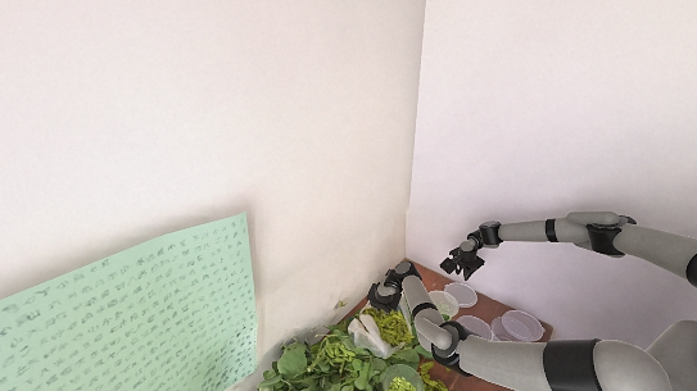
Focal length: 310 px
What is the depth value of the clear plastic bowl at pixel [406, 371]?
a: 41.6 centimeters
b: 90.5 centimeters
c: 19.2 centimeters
b
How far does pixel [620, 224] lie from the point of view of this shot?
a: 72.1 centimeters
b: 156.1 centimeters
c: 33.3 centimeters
a
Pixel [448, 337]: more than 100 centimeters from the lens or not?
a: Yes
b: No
b
